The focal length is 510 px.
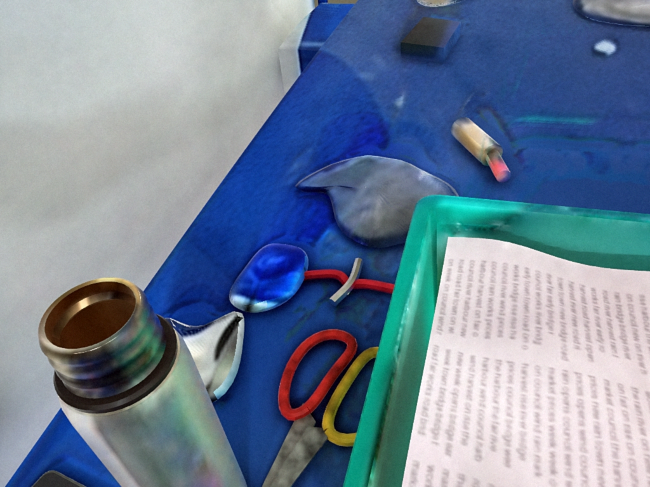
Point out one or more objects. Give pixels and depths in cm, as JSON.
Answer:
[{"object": "silver bottle", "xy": [119, 357], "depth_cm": 22.7}, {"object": "small dark box", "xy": [430, 42], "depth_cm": 94.6}, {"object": "bent red rod", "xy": [365, 284], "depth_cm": 52.0}, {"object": "beige cylinder", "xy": [482, 146], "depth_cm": 66.2}, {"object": "grey pouch", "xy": [382, 215], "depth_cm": 59.4}]

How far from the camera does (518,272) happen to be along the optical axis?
32.1 cm

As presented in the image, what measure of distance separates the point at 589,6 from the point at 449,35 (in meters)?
0.356

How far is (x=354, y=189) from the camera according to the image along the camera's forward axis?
645mm

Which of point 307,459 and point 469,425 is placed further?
point 307,459

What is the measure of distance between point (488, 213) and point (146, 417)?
10.40 inches

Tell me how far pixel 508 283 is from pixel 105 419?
238 mm

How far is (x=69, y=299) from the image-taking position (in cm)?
24.7

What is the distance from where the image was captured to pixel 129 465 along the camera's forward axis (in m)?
0.263

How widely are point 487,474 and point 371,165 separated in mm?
497

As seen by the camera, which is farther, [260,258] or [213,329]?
[260,258]

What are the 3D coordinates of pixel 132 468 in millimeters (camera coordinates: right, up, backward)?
(-100, -118, -265)

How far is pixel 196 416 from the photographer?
0.276 metres

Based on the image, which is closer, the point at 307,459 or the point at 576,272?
the point at 576,272

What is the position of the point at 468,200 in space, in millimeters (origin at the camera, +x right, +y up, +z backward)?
(107, 32, -379)

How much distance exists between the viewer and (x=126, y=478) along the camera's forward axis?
0.900 feet

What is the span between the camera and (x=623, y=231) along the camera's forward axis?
1.148 ft

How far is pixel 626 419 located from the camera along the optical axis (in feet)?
0.820
